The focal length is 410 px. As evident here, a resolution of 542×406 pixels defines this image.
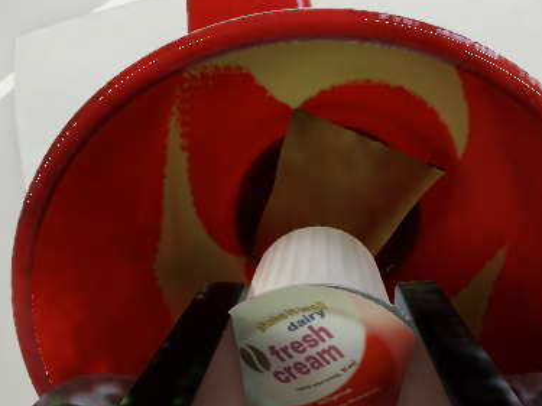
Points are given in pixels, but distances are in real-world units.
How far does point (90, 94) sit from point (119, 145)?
12.6 cm

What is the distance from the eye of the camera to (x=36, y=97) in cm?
16.1

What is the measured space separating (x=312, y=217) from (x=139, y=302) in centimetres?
5.5

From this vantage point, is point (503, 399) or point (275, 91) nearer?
point (503, 399)

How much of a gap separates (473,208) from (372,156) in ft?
0.09

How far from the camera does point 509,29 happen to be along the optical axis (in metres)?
0.13

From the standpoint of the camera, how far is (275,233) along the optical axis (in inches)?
5.16

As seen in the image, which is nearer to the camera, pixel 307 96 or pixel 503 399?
pixel 503 399

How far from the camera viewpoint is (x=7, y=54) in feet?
0.54

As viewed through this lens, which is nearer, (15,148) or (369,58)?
(369,58)

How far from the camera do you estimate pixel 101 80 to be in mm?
156

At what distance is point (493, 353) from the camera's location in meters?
0.07

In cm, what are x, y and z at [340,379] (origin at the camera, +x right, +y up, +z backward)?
(1.0, -2.8, -5.9)

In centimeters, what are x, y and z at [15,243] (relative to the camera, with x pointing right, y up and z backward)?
(-3.4, -0.6, -4.7)

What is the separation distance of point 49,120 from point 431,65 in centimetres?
17.2

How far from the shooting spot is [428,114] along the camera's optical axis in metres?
0.07

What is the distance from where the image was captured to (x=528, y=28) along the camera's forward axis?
12.8 centimetres

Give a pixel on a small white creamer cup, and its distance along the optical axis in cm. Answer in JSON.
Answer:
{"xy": [314, 335], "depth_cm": 5.7}
